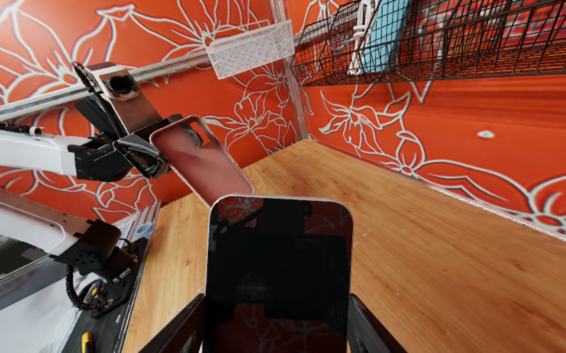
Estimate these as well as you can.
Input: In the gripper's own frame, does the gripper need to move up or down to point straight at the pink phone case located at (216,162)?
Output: Up.
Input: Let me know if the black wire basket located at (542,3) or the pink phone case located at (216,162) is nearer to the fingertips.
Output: The pink phone case.
